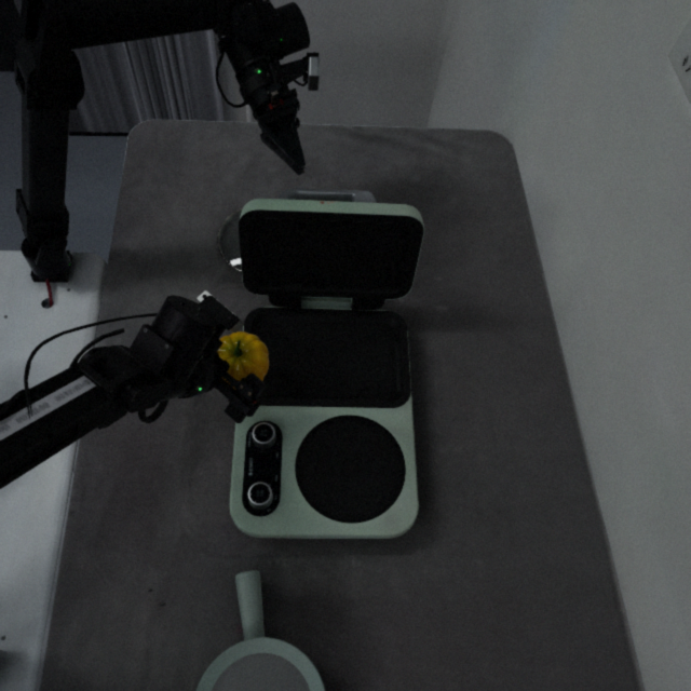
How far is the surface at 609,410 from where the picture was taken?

92.1 cm

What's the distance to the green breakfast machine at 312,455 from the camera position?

90.3 cm

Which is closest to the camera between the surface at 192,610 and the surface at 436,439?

The surface at 192,610

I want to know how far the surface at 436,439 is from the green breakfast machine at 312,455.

20.4 cm

